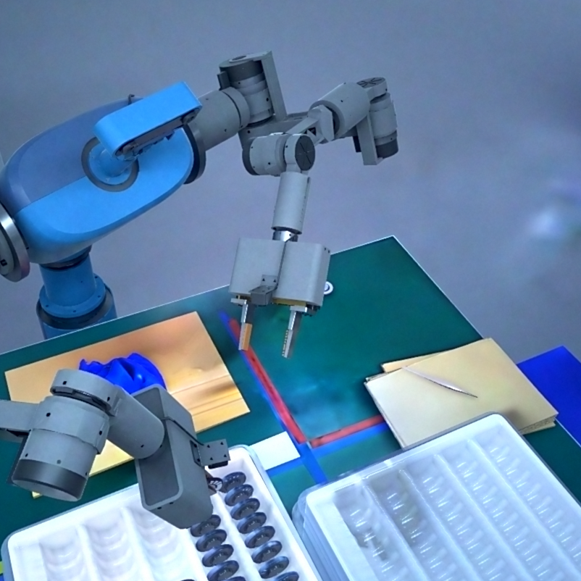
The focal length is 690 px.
**Work out how far the tan rectangular slab at column 465, row 366 is from the camera's viewpoint. Use metres. Use a full sentence.**
The tan rectangular slab at column 465, row 366 lies at roughly 1.2 m from the camera.

**Report the point-to-point distance between pixel column 34, row 238 and the tan rectangular slab at column 465, row 366. Use metres. Use a full sentence.**
The direct distance between pixel column 34, row 238 and the tan rectangular slab at column 465, row 366 works out to 0.7 m.

**When you look at this photo, can you tell me which of the two, pixel column 142, row 295 or pixel column 34, row 238, is positioned farther away from the camera that took it? Use a full sentence.**
Checking pixel column 142, row 295 against pixel column 34, row 238, the farther from the camera turns out to be pixel column 142, row 295.

**Camera-to-pixel column 169, row 322 range? Use metres. Use a full sentence.**
From where the picture was taken, pixel column 169, row 322 is about 1.3 m away.

**distance camera pixel column 304, row 184
Use metres. Use a full sentence.**
The camera's distance to pixel column 304, row 184 comes out to 1.0 m.

**What is the depth value of pixel column 251, row 473? Use metres. Use a full sentence.**
Judging by eye, pixel column 251, row 473 is 0.9 m from the camera.

